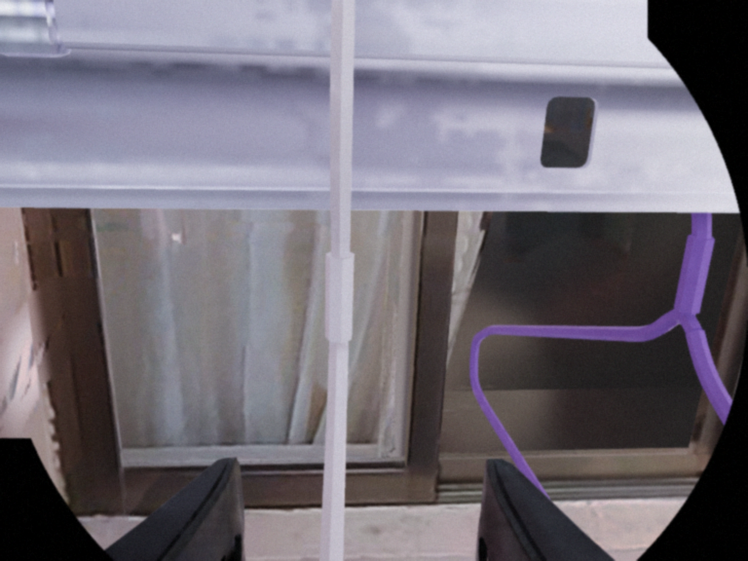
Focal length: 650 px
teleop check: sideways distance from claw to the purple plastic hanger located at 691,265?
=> 10.4 centimetres right
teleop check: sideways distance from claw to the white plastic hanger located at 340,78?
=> 0.5 centimetres left
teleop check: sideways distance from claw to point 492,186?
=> 3.6 centimetres right
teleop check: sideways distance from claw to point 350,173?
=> 0.3 centimetres left
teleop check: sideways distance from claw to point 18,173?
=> 9.0 centimetres left
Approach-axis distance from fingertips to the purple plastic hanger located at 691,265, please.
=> 11.0 centimetres
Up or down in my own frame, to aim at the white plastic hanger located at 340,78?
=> up
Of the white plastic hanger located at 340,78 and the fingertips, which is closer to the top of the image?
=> the white plastic hanger located at 340,78
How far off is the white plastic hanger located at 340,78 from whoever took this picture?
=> 14.2 centimetres
